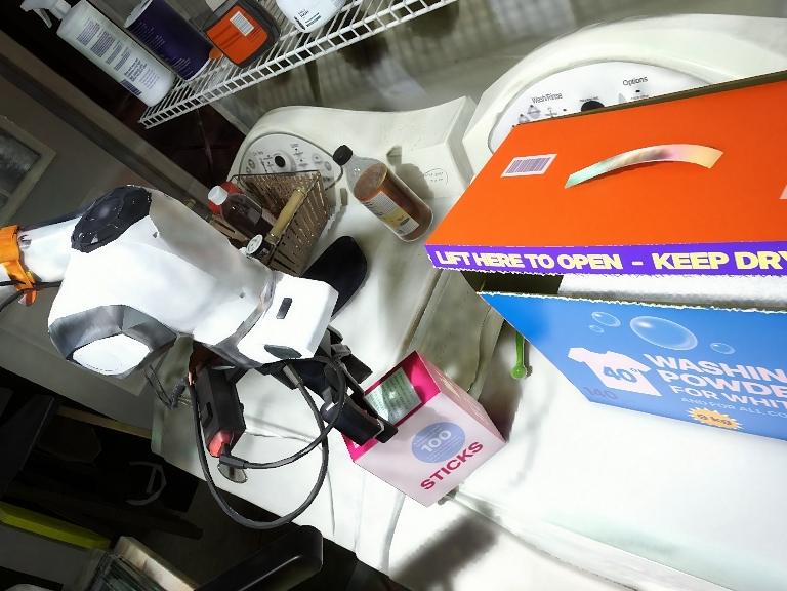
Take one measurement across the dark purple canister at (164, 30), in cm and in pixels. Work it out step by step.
Actual size ≈ 15.4 cm
Edge pixels: (136, 6), (204, 66)
Size in pixels = √((204 − 136)² + (66 − 6)²) = 91 px
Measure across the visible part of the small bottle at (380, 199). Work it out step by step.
Actual size ≈ 6.7 cm
Edge pixels: (370, 211), (401, 179)
Size in pixels = √((401 − 370)² + (211 − 179)²) = 45 px
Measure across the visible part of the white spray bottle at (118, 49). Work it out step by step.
Actual size ≈ 7.9 cm
Edge pixels: (102, 69), (130, 37)
Size in pixels = √((130 − 102)² + (69 − 37)²) = 43 px
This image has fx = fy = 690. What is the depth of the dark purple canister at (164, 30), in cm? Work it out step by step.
Distance from the camera = focal length × actual size / size in pixels = 690 × 15.4 / 91 = 116.8 cm
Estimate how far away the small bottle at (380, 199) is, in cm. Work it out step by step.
Distance from the camera = focal length × actual size / size in pixels = 690 × 6.7 / 45 = 102.7 cm
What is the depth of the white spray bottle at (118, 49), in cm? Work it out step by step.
Distance from the camera = focal length × actual size / size in pixels = 690 × 7.9 / 43 = 126.8 cm
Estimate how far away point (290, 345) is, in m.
0.550
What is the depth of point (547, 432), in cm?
75.1
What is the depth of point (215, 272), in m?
0.538
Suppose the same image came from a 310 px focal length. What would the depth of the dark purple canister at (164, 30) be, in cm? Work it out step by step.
Distance from the camera = focal length × actual size / size in pixels = 310 × 15.4 / 91 = 52.5 cm
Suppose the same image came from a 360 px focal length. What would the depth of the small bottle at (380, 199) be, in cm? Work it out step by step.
Distance from the camera = focal length × actual size / size in pixels = 360 × 6.7 / 45 = 53.6 cm
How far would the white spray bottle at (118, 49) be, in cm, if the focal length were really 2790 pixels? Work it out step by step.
Distance from the camera = focal length × actual size / size in pixels = 2790 × 7.9 / 43 = 512.6 cm
